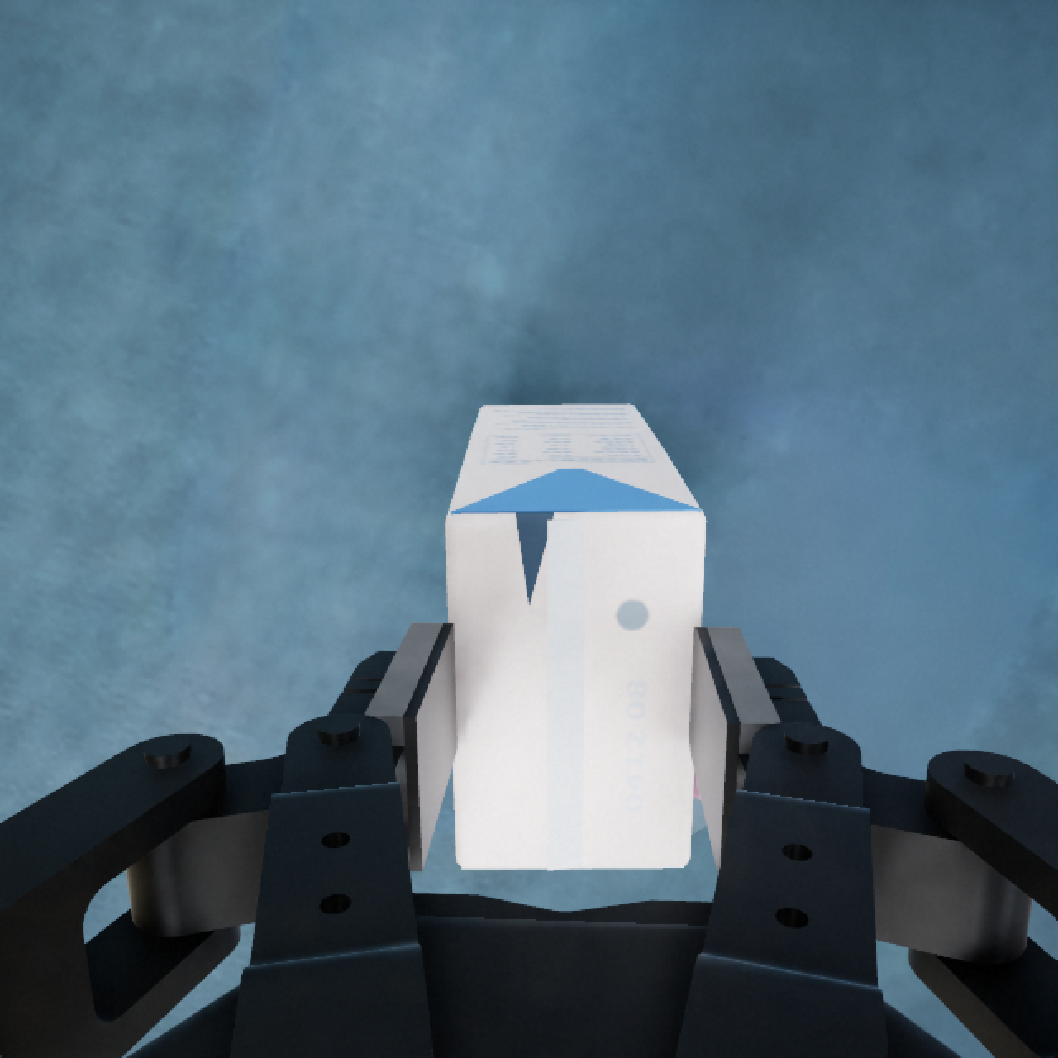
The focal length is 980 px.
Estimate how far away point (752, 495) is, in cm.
28.1
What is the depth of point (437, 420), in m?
0.281
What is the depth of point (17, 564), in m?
0.300
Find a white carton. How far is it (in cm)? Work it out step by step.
Pixel: (538, 733)
Opposite edges: (455, 637), (692, 637)
Size in the image = 692 - 455 = 237 px
Physical size ≈ 3.8 cm
Distance = focal length · physical size / size in the image = 980 · 3.8 / 237 = 15.7 cm
